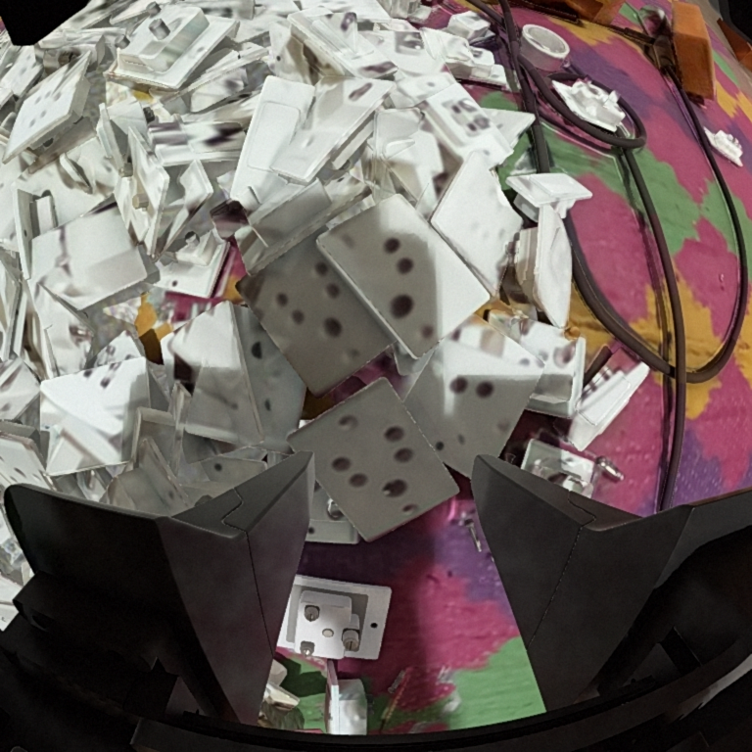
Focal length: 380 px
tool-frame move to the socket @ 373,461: Left by 0.006m / down by 0.010m / forward by 0.026m.
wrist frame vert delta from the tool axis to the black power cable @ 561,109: Up by 0.172m.
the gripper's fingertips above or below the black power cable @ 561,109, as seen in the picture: Below.
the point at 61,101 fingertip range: 0.202m.
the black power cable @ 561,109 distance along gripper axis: 0.110m.
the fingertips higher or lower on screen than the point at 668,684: Higher.
